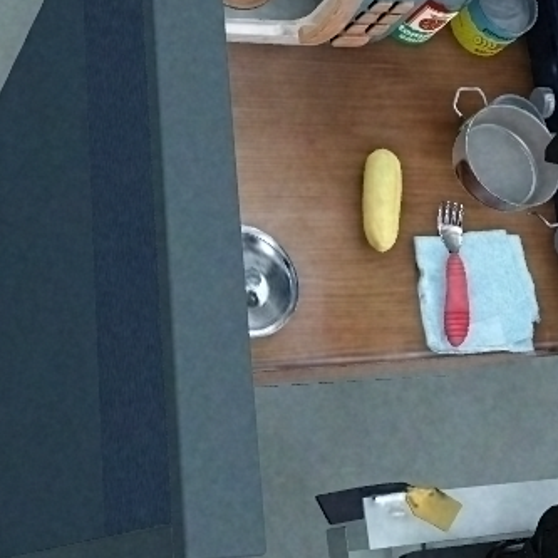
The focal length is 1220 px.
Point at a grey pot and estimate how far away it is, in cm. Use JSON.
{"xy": [496, 144], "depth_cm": 103.6}
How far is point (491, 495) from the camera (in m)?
1.021
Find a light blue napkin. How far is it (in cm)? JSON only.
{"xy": [495, 329], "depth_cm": 107.1}
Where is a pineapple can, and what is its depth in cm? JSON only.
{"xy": [490, 37], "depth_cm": 113.4}
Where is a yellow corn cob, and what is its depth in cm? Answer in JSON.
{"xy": [376, 213], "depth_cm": 103.8}
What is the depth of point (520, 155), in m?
1.041
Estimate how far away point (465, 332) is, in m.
1.042
